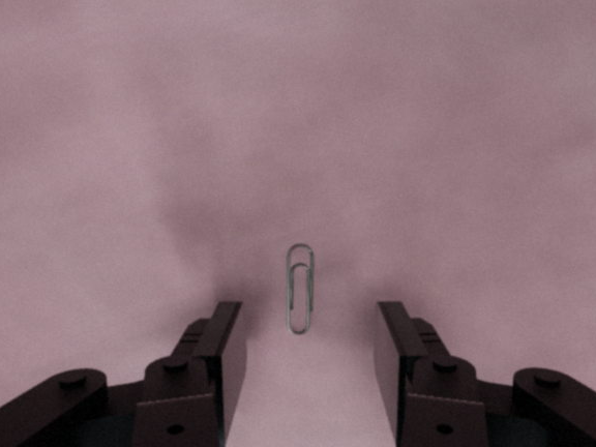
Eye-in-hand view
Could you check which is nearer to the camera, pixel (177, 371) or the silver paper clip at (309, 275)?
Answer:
pixel (177, 371)
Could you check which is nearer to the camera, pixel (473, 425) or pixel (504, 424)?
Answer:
pixel (473, 425)
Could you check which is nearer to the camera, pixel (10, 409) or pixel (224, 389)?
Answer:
pixel (10, 409)
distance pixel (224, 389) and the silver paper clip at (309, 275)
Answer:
~0.048 meters
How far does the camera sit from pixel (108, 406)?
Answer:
~0.106 meters
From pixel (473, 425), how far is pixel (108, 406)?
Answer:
~0.068 meters
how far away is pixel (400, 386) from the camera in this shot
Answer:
~0.118 meters
